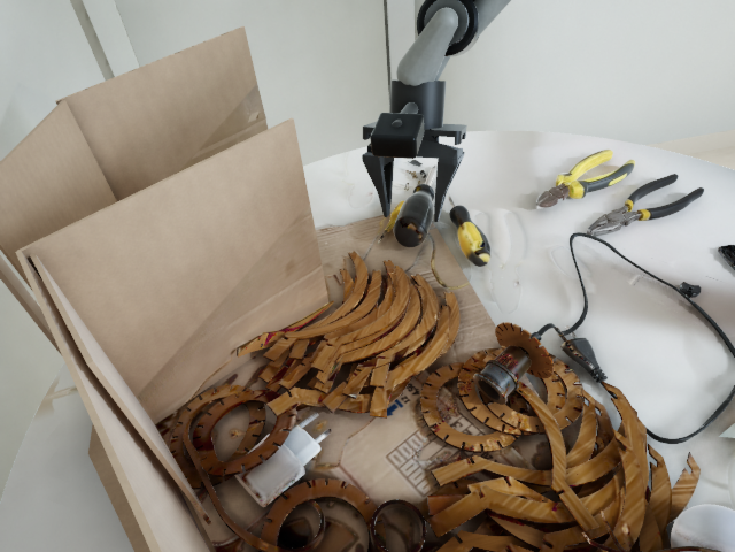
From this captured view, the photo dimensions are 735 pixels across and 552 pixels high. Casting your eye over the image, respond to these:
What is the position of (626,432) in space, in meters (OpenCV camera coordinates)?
(0.194, 0.117, 0.395)

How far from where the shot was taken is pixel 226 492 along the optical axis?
0.412 metres

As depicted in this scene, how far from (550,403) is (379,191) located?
0.912ft

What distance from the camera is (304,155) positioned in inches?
69.26

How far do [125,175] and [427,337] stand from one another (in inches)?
13.67

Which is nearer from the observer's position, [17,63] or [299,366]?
[299,366]

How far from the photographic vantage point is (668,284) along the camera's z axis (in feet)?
1.734

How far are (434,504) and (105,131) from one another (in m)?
0.444

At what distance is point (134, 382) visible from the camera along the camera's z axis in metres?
0.424

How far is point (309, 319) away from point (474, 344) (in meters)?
0.164

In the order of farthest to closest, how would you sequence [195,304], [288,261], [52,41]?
[52,41]
[288,261]
[195,304]

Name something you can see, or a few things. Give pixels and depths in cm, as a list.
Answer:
- black screwdriver (418,206): 60.0 cm
- notched brown ring (211,461): 40.9 cm
- white plug adapter (293,452): 41.1 cm
- curved brown strip (300,336): 50.7 cm

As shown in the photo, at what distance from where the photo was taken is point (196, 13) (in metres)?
1.411

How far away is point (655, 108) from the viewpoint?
1.896m

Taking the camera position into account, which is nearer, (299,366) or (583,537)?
(583,537)

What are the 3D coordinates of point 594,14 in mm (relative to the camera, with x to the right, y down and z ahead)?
(694, -800, 1619)

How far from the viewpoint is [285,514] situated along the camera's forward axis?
386 millimetres

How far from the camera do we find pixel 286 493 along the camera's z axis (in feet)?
1.298
